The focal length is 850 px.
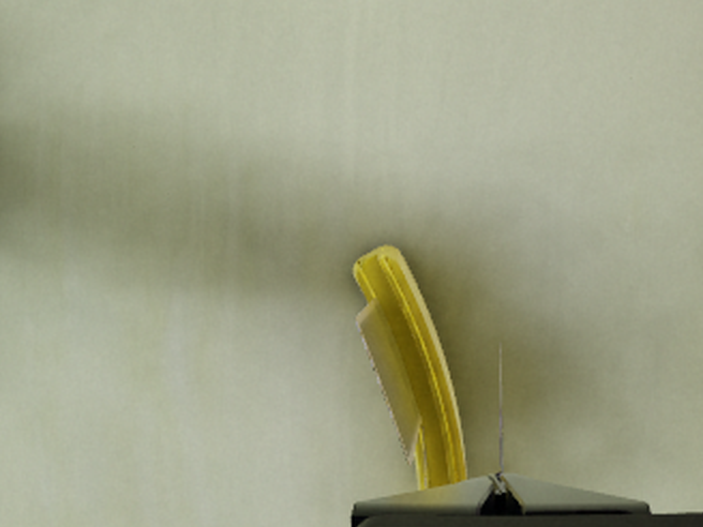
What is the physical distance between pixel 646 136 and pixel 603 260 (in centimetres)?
6.7

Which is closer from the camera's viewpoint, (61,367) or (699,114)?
(699,114)

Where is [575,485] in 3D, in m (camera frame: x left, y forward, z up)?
(-0.116, 0.421, -0.116)

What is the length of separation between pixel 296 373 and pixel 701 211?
22.3cm

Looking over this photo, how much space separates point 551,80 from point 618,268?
101 millimetres

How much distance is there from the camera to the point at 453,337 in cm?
42.1

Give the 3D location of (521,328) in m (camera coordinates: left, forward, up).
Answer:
(-0.085, 0.418, -0.033)

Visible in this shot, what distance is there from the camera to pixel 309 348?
428 millimetres

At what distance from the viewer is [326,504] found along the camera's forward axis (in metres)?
0.433

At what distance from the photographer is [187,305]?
1.417 ft

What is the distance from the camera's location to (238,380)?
1.418 ft

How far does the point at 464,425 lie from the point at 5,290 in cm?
25.7

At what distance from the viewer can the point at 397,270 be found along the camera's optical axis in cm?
37.8

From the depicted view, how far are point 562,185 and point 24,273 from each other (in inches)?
11.26

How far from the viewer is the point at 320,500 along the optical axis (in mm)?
433

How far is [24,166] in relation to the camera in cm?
43.5

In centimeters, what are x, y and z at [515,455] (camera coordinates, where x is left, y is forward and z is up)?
(-8.3, 42.2, -9.9)

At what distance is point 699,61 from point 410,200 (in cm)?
16.5

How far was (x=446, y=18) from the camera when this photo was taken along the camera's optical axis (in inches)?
16.20
